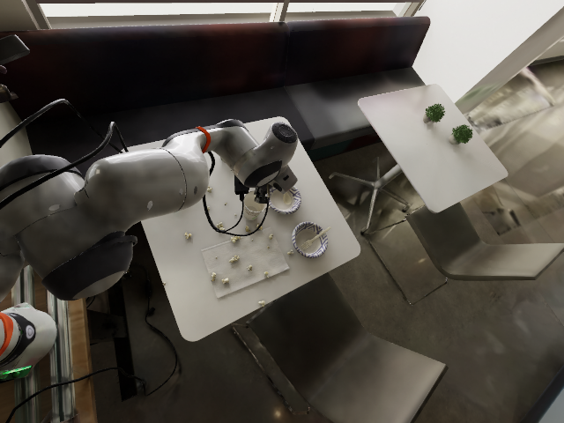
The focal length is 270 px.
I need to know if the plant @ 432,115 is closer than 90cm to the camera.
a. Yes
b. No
b.
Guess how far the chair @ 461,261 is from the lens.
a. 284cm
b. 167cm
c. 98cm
b.
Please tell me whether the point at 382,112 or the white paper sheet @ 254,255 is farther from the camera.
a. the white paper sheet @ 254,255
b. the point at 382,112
b.
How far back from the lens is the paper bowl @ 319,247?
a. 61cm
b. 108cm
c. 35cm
b.
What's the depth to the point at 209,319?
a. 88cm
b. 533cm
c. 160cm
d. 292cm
a.
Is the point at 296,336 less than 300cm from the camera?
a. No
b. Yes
b.
